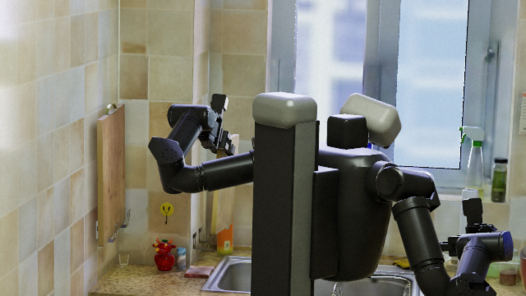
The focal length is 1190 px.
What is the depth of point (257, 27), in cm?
407.0
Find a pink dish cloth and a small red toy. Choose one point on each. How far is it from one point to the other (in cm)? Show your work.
Pink dish cloth: pixel (205, 271), depth ≈ 387.5 cm
Small red toy: pixel (162, 248), depth ≈ 389.3 cm
Gap across the image ≈ 15.9 cm
Depth gap = 389.3 − 387.5 = 1.8 cm
Straight-line distance = √(gap across the image² + depth gap²) = √(15.9² + 1.8²) = 16.0 cm
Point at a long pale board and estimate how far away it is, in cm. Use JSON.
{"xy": [224, 201], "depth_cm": 383.6}
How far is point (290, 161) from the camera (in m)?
2.93
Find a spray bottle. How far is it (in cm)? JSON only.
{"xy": [476, 166], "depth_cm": 404.6}
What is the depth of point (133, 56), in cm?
388.5
